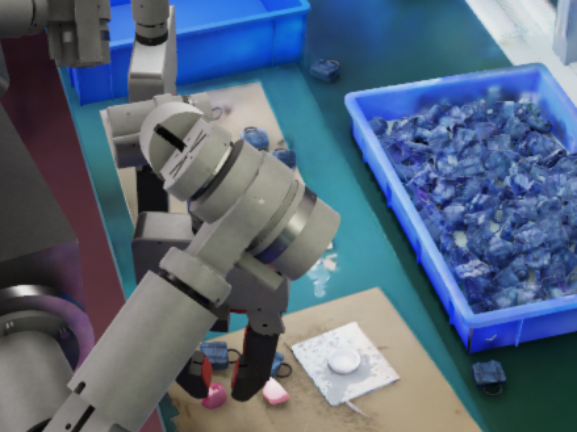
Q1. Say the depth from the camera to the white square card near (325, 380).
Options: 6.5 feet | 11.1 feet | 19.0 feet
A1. 6.5 feet

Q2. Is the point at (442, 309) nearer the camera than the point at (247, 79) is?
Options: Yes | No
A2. Yes

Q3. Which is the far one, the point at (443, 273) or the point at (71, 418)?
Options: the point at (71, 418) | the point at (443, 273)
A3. the point at (443, 273)

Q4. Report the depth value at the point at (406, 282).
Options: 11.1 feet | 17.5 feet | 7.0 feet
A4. 7.0 feet

